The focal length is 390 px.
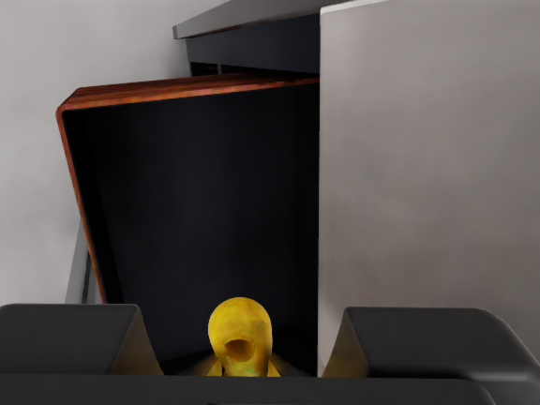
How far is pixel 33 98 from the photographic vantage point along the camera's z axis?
429mm

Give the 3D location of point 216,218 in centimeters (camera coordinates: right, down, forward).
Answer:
(-5.4, 1.6, 37.6)

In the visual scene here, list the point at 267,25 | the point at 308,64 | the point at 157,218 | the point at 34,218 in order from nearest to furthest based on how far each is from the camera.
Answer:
the point at 308,64 → the point at 267,25 → the point at 157,218 → the point at 34,218

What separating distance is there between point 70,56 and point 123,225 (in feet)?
0.75

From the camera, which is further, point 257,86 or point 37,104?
point 37,104

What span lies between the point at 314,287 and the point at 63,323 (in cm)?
37.3

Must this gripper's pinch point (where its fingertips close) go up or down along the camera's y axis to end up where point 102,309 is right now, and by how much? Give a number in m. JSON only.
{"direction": "up", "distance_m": 0.050}

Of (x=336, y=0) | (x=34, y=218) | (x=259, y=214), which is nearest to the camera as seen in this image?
(x=336, y=0)

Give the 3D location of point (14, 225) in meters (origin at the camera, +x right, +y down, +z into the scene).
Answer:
(-0.326, 0.029, 0.467)

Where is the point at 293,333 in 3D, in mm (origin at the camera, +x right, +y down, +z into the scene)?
(27, 151, 450)

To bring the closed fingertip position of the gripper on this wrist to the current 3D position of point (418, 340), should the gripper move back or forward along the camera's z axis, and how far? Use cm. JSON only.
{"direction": "back", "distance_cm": 10.8}

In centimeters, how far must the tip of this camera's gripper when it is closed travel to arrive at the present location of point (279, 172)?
25.0

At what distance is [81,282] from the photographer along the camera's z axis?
34.0 cm

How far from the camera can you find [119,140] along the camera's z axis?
31.7cm

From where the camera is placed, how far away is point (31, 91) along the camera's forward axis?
42.6cm

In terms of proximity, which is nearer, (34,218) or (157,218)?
(157,218)

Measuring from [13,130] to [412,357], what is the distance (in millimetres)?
512

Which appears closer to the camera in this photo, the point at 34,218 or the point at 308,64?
the point at 308,64

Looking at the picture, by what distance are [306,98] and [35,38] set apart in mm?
313

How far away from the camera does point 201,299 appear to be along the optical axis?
1.319 ft

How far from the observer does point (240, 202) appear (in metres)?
0.38

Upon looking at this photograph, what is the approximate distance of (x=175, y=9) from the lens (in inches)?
17.88

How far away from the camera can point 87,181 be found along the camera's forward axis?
0.26m

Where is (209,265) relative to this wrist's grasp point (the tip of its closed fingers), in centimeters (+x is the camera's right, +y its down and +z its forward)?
(-5.1, 0.2, 23.8)

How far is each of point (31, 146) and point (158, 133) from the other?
225mm

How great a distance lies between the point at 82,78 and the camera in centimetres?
44.1

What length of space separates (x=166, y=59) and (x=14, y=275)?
0.35m
